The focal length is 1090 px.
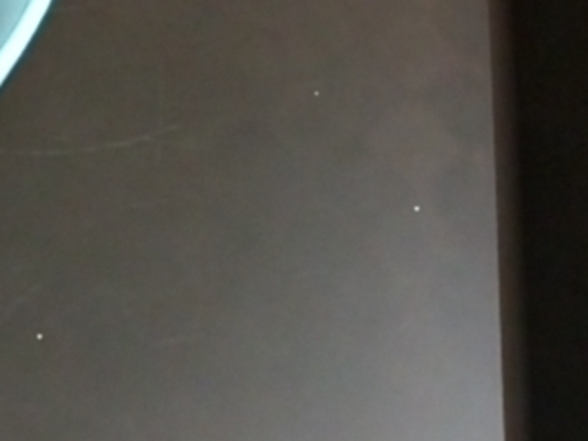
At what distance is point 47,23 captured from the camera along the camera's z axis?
0.164m

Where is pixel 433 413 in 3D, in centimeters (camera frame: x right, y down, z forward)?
(1.9, 2.7, 15.7)

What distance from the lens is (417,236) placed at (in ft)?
0.552

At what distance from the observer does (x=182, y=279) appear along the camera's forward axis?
0.504 ft

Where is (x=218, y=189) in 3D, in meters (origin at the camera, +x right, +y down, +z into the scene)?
(-0.011, -0.005, 0.161)

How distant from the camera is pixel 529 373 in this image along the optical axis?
16.2 cm

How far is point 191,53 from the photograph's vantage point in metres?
0.170

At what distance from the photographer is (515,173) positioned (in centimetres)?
17.7

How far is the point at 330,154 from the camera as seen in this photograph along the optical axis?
16.9 centimetres

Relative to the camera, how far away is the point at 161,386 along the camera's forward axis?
0.480 feet

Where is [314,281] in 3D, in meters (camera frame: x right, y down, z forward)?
(0.003, 0.009, 0.160)

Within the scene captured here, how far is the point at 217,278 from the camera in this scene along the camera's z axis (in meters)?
0.155
